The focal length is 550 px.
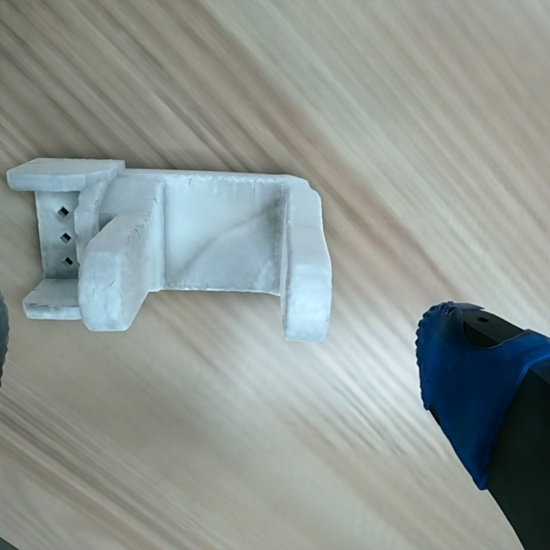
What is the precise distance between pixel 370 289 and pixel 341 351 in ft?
0.083

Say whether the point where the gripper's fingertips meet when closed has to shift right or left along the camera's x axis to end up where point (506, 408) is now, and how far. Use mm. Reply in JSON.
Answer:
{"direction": "right", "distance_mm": 50}

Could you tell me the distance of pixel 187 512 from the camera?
219mm

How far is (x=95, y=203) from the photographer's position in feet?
0.472

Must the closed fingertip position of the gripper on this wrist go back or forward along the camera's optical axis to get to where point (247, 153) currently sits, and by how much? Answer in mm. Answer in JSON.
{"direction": "forward", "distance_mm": 52}

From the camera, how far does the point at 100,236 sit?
0.126 m

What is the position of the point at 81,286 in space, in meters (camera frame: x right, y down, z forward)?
(-0.041, 0.002, 0.117)

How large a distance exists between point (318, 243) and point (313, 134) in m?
0.049

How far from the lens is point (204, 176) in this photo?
0.161 m

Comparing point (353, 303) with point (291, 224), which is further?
point (353, 303)

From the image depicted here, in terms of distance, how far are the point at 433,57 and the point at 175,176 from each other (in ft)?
0.269

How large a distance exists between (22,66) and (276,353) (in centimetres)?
12.0

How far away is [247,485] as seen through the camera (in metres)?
0.215

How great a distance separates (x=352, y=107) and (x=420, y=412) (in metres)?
0.113

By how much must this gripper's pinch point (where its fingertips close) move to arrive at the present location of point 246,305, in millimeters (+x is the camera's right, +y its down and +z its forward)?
(2, 3, 70)

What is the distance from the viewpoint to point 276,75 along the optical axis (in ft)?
0.523

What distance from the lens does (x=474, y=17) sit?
15.4 cm

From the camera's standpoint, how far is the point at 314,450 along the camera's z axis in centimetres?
20.9

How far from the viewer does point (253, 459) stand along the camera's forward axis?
0.689 feet

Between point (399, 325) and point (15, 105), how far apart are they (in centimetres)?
14.0

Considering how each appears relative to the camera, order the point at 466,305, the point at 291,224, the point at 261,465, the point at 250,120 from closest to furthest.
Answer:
the point at 466,305
the point at 291,224
the point at 250,120
the point at 261,465

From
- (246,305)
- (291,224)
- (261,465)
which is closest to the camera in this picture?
(291,224)

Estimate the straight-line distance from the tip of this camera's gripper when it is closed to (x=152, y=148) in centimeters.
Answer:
7.3

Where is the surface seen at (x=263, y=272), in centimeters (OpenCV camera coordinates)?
(-0.4, -0.1, 17.2)

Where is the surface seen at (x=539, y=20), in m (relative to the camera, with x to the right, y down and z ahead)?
(0.075, -0.072, 0.155)

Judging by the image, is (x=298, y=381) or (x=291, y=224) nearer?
(x=291, y=224)

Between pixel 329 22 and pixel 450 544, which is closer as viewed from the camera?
pixel 329 22
